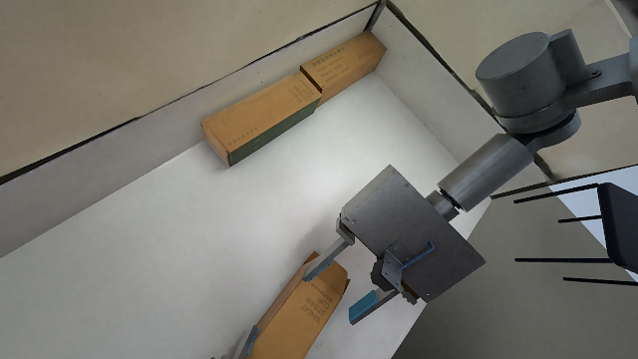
Operator: Which one is more distant from the lens: the spot at pixel (637,71) or the brown cardboard box at (322,70)?
Robot: The brown cardboard box at (322,70)
Operator: Now determine: the spot at pixel (325,91) or the spot at pixel (415,229), which is farther from the camera?
Robot: The spot at pixel (325,91)
Operator: Give me the depth of the spot at pixel (310,62). Measure in m.
Robot: 0.464 m
Operator: how far away is the spot at pixel (559,61) from the camera in this shot
Measure in m.
Robot: 0.190 m
Operator: Tell me: the spot at pixel (599,69) or the spot at pixel (233,106), which is nearer the camera?
Robot: The spot at pixel (599,69)
Operator: Roughly how far is the spot at pixel (310,62) from the brown cardboard box at (322,70) in the actual scene? Measure in m.
Robot: 0.027 m
